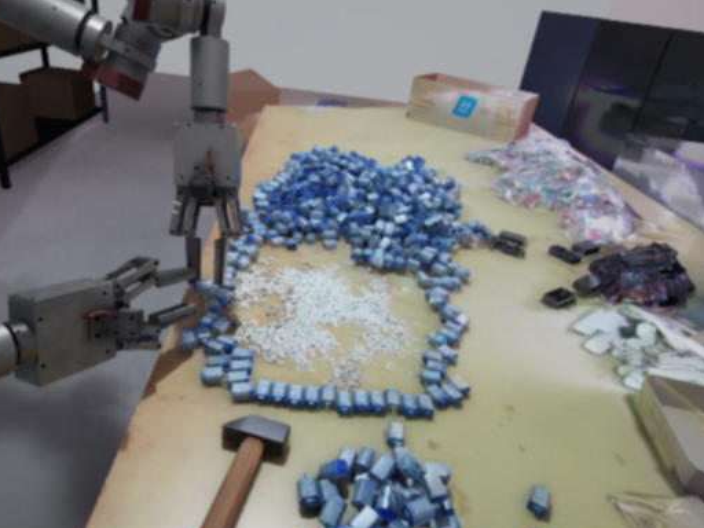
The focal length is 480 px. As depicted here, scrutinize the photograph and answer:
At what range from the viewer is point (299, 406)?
58.4cm

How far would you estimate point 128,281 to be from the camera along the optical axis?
50.9cm

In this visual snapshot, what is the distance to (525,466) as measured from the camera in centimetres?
56.5

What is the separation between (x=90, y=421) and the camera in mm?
1388

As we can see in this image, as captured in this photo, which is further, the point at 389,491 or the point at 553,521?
the point at 553,521

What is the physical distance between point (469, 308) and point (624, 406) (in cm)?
25.7

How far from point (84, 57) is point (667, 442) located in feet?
3.282

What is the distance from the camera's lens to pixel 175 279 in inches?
22.78

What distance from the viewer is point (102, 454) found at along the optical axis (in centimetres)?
130.7

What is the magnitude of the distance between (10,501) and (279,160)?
108.0 centimetres

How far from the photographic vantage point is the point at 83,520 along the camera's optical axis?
115.6 centimetres

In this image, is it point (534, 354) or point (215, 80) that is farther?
point (534, 354)

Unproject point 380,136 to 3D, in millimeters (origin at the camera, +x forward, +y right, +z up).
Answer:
(1700, 98, 457)

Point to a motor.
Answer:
(414,512)

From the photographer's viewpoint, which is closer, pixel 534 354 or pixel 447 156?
pixel 534 354

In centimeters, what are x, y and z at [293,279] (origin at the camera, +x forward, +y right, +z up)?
(81.7, -10.1, -2.5)

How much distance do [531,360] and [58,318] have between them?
0.618 metres

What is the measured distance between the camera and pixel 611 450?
0.606m
